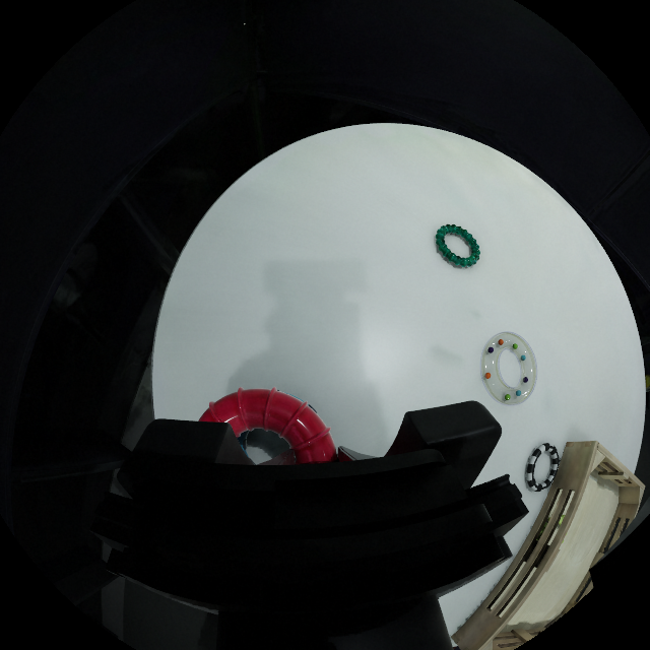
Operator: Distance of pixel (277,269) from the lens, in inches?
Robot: 10.6 inches.
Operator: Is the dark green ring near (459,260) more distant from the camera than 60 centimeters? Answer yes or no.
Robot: No.
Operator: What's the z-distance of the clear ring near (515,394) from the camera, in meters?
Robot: 0.209 meters.
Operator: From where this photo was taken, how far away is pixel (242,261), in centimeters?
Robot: 27.2 centimeters.
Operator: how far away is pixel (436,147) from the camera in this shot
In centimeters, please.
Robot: 37.9 centimeters.
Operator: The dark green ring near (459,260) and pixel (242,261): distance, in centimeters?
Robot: 25.1 centimeters.
